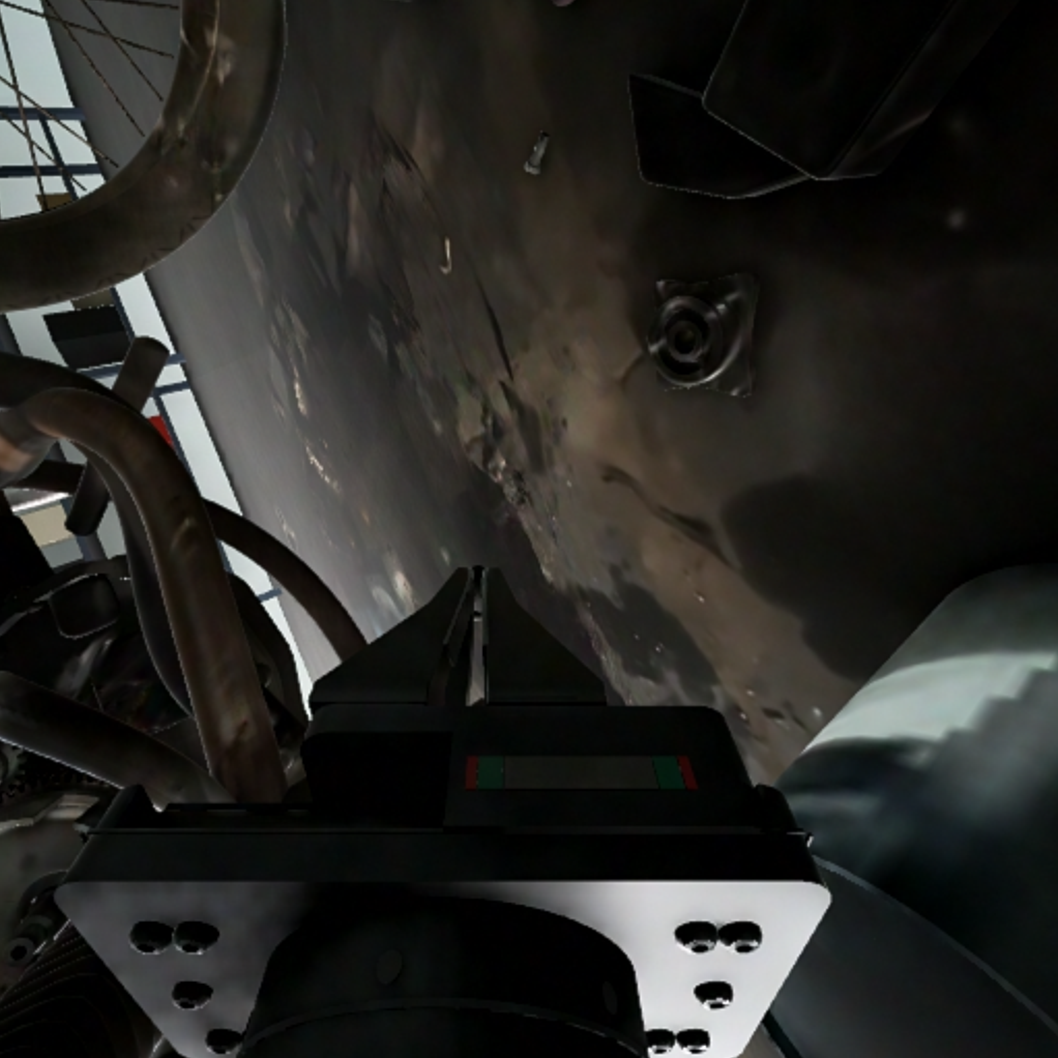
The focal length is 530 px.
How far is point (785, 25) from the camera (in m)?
0.156
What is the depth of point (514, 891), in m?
0.069
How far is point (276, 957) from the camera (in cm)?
7.4
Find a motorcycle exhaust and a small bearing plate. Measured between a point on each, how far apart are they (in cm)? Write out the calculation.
Motorcycle exhaust: pixel (1, 454), depth ≈ 27.1 cm
Small bearing plate: pixel (669, 348), depth ≈ 25.8 cm
Offset across the image ≈ 33.9 cm
Depth offset = 27.1 - 25.8 = 1.3 cm
Distance = √(offset across the image² + depth offset²) = √(33.9² + 1.3²) = 33.9 cm
